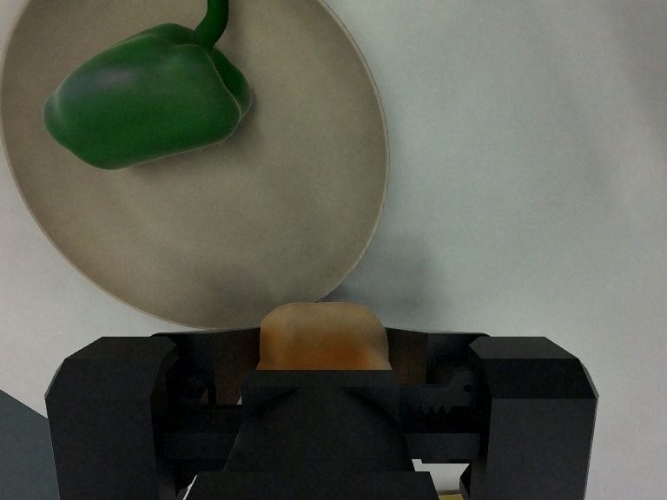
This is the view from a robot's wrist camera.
How far is the spot at (145, 488) from where the picture was taken?
Close to 109 millimetres.

How far is the spot at (279, 363) from where the picture was taken?
Close to 178 millimetres.

How far is the spot at (582, 68) from where the picture was taken?
Close to 199 millimetres.

How far is the spot at (308, 198) from where the picture was taken?
Close to 224 millimetres.

